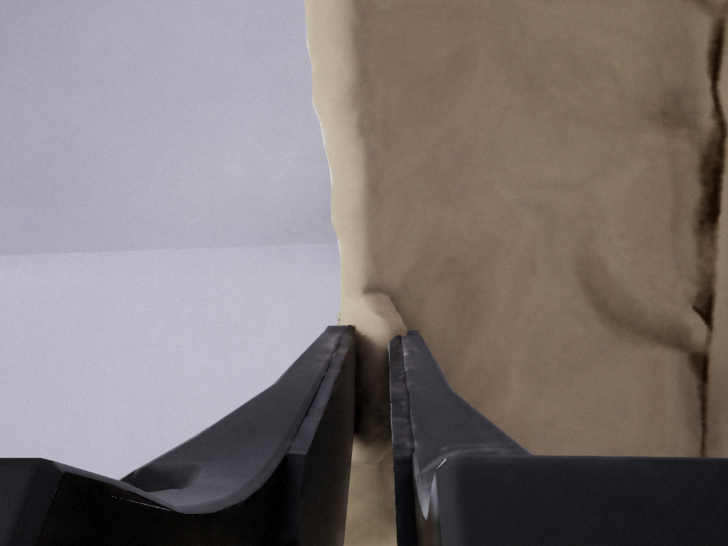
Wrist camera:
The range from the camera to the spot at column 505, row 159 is 6.7 inches.
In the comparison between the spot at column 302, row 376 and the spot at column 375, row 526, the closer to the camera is the spot at column 302, row 376.
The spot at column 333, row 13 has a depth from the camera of 6.2 inches.
